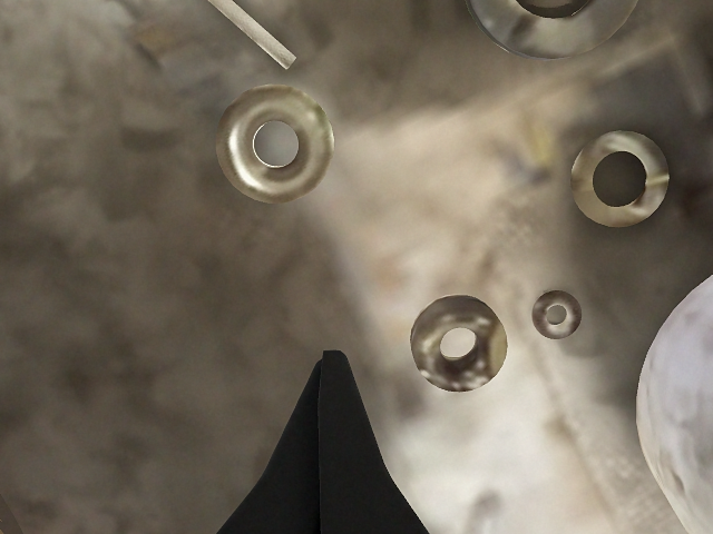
In the gripper's forward direction, the gap from the tips to the washer seen at (654, 170) measures 148 millimetres.
Relative to the jaws, the side-to-side position of the thin rod is 39 millimetres left.
The gap between the jaw tips and the small metal ring seen at (265, 177) is about 152 millimetres.
The straight-line distance between the gripper tips and the point at (247, 184) is 153 millimetres.
The off-center distance of the washer seen at (654, 170) from the gripper centerline is 108 millimetres right.
Depth-wise, along the approach, the thin rod lies in front of the fingers by 172 millimetres.
The approach depth from the fingertips to the point at (637, 134) is about 154 millimetres.
